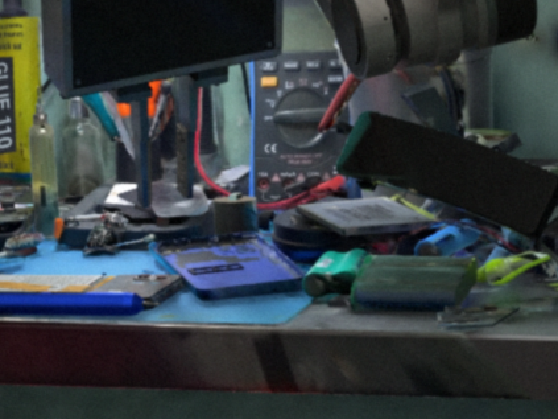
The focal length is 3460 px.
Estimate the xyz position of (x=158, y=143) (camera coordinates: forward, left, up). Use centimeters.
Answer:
(266.9, 9.3, 5.1)

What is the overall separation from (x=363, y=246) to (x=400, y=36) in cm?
39.0

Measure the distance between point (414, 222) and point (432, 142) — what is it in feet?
0.44

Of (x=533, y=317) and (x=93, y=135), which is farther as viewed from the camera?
(x=93, y=135)

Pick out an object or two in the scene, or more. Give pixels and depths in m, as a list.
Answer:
- blue phone back cover (249,250): 2.523 m
- long black slab (504,188): 2.281 m
- slim blue bar (125,303): 2.340 m
- green battery pack (412,290): 2.321 m

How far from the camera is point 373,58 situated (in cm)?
207.0

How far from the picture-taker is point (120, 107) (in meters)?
2.66

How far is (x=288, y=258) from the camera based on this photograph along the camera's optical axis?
2461mm

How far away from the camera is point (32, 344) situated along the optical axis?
7.756 feet

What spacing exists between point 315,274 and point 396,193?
195mm

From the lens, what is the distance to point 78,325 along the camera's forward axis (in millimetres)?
2350

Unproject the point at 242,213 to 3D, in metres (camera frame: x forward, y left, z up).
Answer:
(2.549, 0.027, -0.003)

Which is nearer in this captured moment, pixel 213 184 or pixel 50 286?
pixel 50 286

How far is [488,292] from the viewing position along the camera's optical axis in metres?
2.37

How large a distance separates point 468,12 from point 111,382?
1.390 feet

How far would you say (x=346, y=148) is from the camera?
7.688 ft

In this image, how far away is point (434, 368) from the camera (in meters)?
2.27
